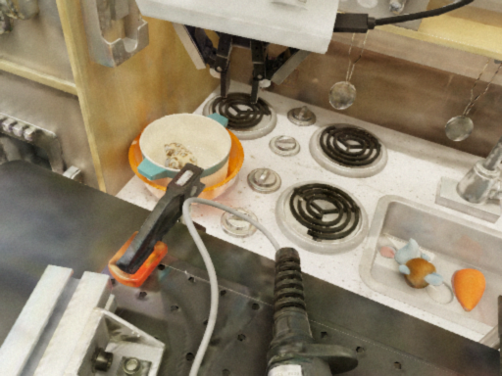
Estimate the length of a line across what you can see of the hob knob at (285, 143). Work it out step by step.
Real size ~ 3.6 cm
Edges: (274, 143), (295, 143)
Apparent size = 295 - 274 = 21 px
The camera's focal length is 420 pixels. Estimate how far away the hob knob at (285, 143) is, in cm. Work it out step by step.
Depth = focal length * real size / apparent size = 420 * 3.6 / 21 = 72.0 cm
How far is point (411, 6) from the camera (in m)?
0.49
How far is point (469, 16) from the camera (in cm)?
55.3
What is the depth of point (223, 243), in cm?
34.6
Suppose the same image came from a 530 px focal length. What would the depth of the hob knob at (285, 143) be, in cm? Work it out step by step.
Depth = focal length * real size / apparent size = 530 * 3.6 / 21 = 90.9 cm
